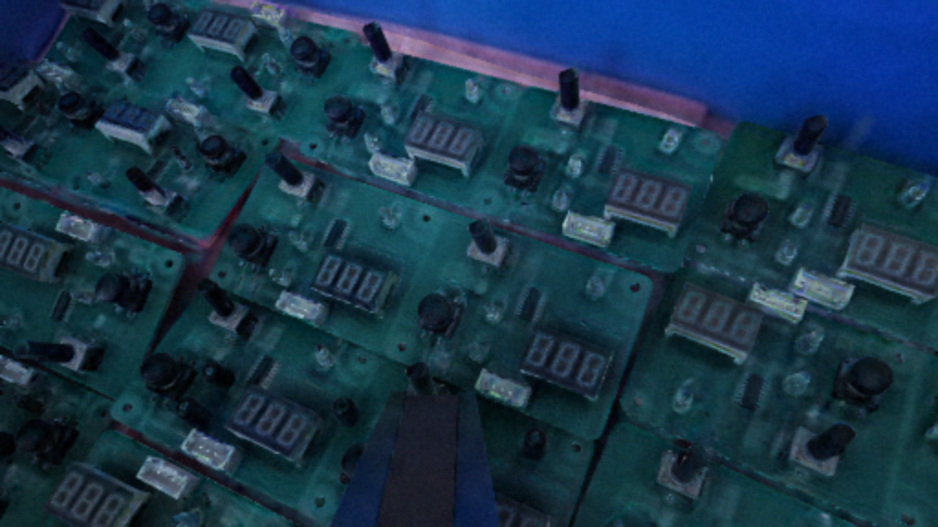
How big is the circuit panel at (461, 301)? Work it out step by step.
True size ≈ 13.1 cm
Edge pixels: (234, 221), (628, 361)
Size in the image = √((628 − 234)² + (361 − 221)²) = 418 px
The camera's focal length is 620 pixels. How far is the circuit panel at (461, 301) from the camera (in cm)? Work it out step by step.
Distance = focal length × true size ÷ size in the image = 620 × 13.1 ÷ 418 = 19.4 cm
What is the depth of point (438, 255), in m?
0.20
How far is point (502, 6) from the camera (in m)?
0.21
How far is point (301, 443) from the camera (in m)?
0.17
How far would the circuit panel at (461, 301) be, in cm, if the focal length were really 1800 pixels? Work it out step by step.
Distance = focal length × true size ÷ size in the image = 1800 × 13.1 ÷ 418 = 56.4 cm
